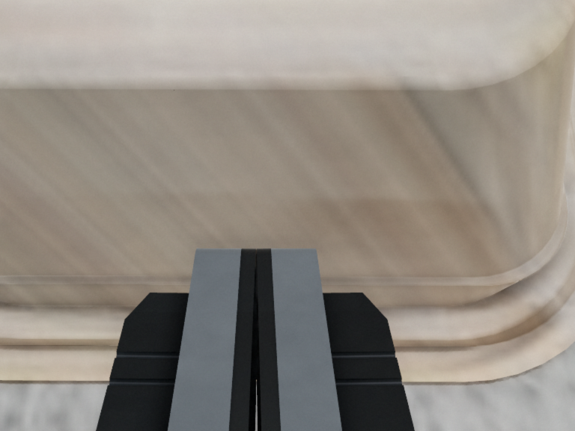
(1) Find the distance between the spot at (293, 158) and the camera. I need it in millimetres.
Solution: 104
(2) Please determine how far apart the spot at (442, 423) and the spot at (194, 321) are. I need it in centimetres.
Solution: 6.2
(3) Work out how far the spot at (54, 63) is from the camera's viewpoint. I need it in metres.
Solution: 0.092
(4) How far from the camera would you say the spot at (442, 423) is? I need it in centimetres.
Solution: 13.1
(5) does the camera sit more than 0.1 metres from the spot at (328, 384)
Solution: No.
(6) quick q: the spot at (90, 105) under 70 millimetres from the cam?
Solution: No.
